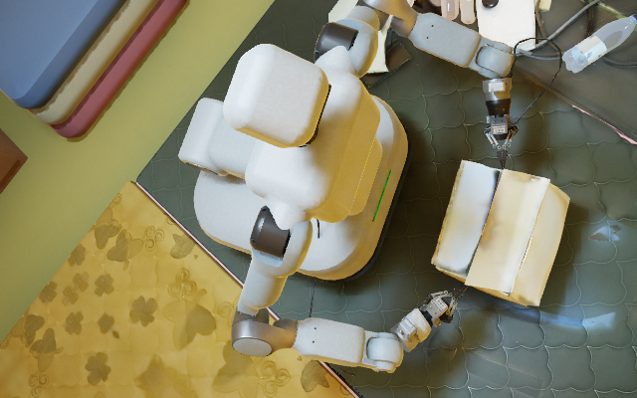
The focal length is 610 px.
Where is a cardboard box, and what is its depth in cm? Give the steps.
Position in the image: (493, 196)
Endpoints: (483, 291), (518, 172)
Size in pixels = √((518 - 483)² + (291 - 172)²) = 124 px
Physical size ≈ 32.6 cm
Distance from the camera = focal length × physical size / size in pixels = 610 × 32.6 / 124 = 160.4 cm
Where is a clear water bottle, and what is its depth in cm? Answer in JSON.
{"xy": [603, 40], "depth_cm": 184.9}
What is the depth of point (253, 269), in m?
1.34
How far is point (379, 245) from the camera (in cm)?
188.5
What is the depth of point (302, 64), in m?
1.01
